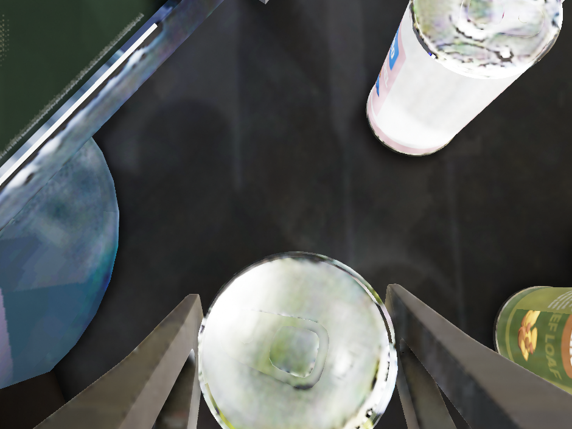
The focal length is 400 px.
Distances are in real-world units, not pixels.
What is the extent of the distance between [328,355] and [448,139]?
0.146m

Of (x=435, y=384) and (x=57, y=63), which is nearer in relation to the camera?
(x=435, y=384)

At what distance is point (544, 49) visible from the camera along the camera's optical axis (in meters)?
0.141

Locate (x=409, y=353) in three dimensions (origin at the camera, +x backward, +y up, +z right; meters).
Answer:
(-0.102, -0.035, 0.031)

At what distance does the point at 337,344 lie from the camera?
0.109m

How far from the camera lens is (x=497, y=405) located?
0.060 metres

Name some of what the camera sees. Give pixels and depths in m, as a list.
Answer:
- can (331,372): 0.107 m

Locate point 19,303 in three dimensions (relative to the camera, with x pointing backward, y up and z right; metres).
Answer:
(-0.203, -0.046, -0.137)

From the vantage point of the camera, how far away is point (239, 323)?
108mm

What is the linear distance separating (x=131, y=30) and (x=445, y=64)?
11.8 centimetres

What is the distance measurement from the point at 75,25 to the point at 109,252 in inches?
4.66

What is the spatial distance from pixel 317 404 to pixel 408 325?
0.109 ft

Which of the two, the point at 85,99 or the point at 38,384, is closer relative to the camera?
the point at 85,99

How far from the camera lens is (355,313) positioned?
4.34 inches

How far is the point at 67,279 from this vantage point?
0.676 ft

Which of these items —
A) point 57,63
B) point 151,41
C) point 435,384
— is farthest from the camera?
point 151,41

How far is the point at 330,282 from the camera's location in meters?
0.112

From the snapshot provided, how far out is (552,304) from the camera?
17.4 cm
